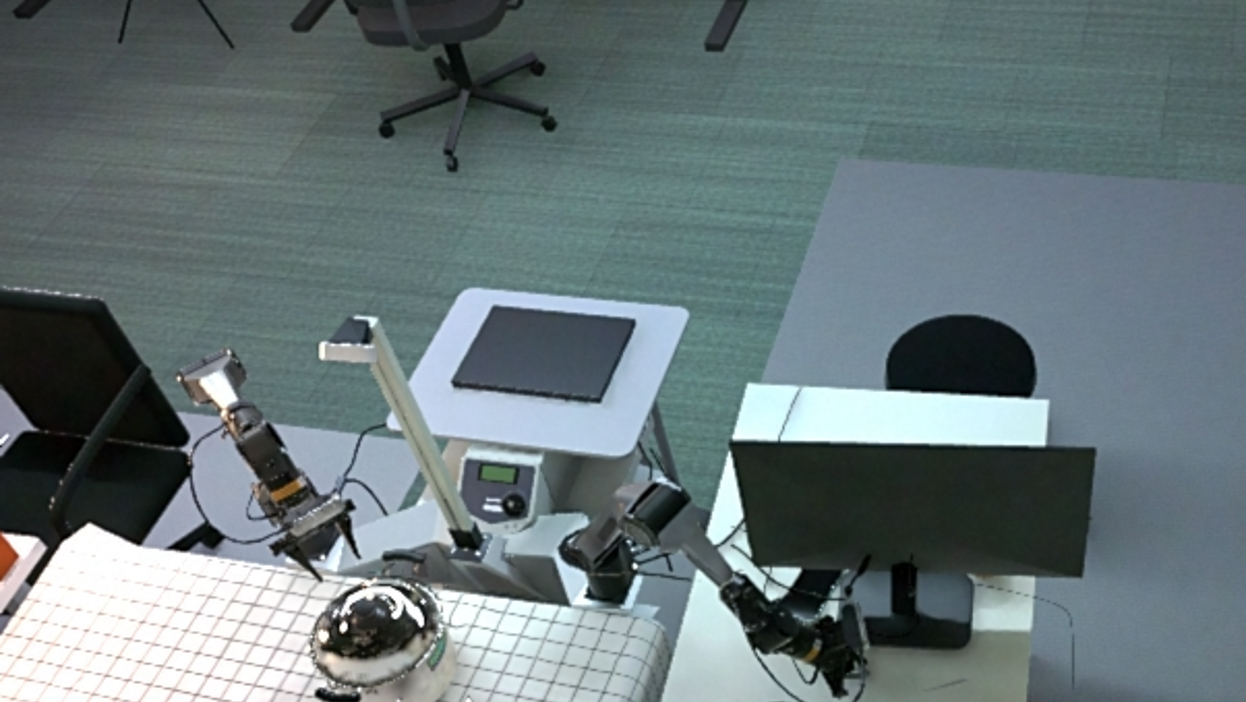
1. distance camera the monitor at [998, 514]
a) 1.40 m
b) 2.09 m
b)
2. How wide should I open the fingers to get around the silver pot lid at [371, 645]?
a) 0.21 m
b) 0.13 m
a)
3. Along the viewing direction, how far away is the silver pot lid at [371, 645]?
a) 2.19 m
b) 3.41 m
a)
4. Can you estimate how far the silver pot at [417, 690] is from the silver pot lid at [371, 645]?
a) 0.11 m
b) 0.08 m
a)
5. Distance of the silver pot at [417, 690] from the lens?
a) 2.24 m
b) 1.28 m
a)
